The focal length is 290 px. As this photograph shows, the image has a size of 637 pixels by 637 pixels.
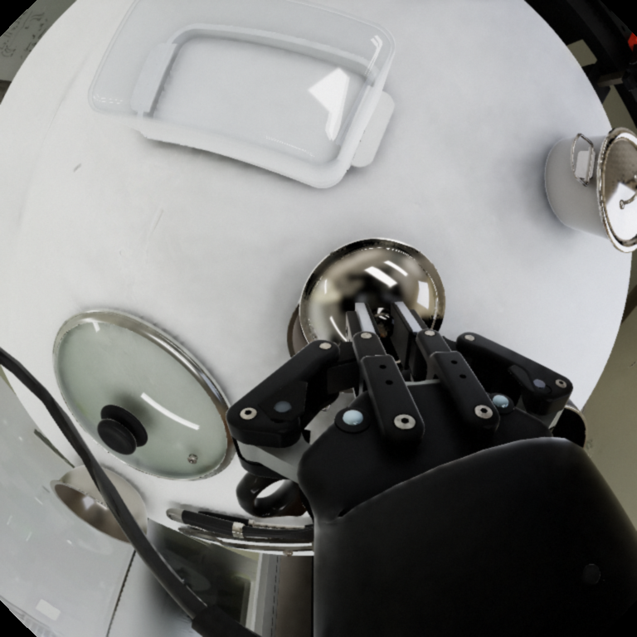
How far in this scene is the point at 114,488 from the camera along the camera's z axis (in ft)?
0.212

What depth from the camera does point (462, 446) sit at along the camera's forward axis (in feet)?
0.231

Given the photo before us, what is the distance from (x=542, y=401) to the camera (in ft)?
0.262

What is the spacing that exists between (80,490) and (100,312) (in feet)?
0.874

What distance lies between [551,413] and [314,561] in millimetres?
97

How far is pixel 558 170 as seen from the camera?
0.153 metres

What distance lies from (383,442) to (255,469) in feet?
0.148

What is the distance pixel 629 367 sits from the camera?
0.822 meters

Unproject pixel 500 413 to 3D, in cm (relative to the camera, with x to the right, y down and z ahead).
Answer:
(5.9, 3.1, 7.9)

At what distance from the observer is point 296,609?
0.580 metres

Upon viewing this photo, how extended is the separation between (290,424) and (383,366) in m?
0.038

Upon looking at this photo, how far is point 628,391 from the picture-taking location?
0.765 m

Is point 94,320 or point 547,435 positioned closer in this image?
point 547,435

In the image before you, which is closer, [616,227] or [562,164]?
[616,227]

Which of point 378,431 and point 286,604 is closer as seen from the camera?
point 378,431

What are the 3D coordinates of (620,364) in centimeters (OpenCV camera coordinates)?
(148.0, 22.5, 87.1)

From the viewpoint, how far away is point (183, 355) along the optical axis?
0.761 feet
